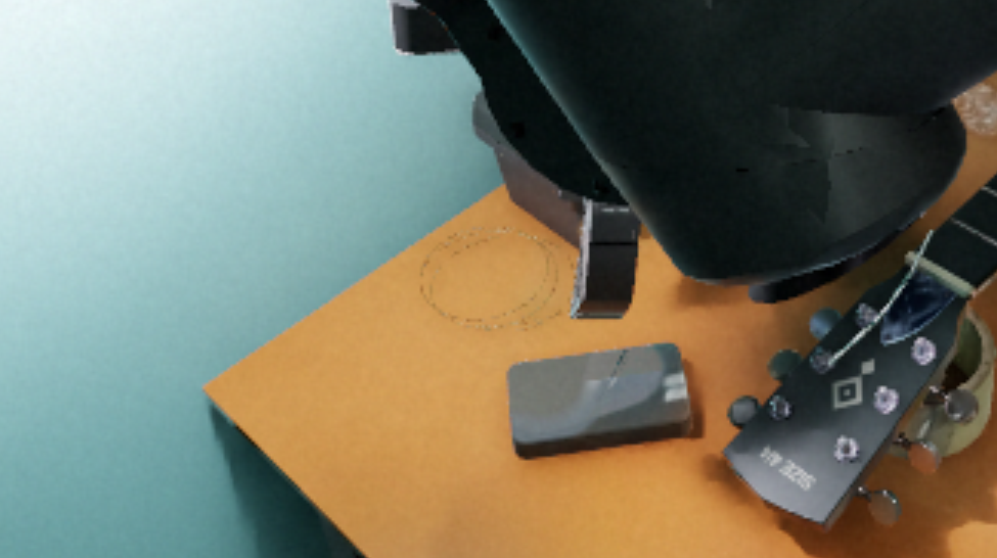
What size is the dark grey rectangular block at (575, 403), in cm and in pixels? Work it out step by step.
True span ≈ 10.5 cm
Edge pixels: (509, 413), (687, 387)
Span in pixels = √((687 − 509)² + (413 − 387)²) = 180 px
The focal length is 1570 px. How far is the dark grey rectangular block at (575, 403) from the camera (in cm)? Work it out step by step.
Distance = focal length × true span ÷ span in pixels = 1570 × 10.5 ÷ 180 = 91.6 cm
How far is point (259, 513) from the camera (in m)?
1.06
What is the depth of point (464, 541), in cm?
86.8
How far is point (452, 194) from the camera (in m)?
1.06
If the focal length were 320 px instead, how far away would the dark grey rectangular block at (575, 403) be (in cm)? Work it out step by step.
Distance = focal length × true span ÷ span in pixels = 320 × 10.5 ÷ 180 = 18.7 cm
